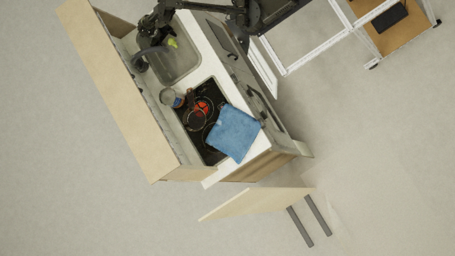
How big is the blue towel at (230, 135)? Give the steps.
Actual span: about 15.9 cm
Edge pixels: (221, 152), (245, 112)
Span in pixels = sqrt((245 - 221)^2 + (152 - 112)^2) = 47 px
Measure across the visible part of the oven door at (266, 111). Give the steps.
Actual span: about 34.0 cm
Edge pixels: (241, 70), (287, 146)
Span in pixels = sqrt((287 - 241)^2 + (146 - 70)^2) = 89 px
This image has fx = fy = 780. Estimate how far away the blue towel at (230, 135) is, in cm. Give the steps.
Depth = focal length * actual span / span in pixels = 780 * 15.9 / 47 = 263.9 cm
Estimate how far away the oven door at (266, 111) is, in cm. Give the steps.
Depth = focal length * actual span / span in pixels = 780 * 34.0 / 89 = 298.0 cm
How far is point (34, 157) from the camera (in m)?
3.72
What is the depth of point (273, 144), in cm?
272.0
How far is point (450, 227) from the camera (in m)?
3.09
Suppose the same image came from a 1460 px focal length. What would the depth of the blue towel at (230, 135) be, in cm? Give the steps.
Depth = focal length * actual span / span in pixels = 1460 * 15.9 / 47 = 493.9 cm
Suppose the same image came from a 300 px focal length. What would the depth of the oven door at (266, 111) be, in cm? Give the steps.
Depth = focal length * actual span / span in pixels = 300 * 34.0 / 89 = 114.6 cm
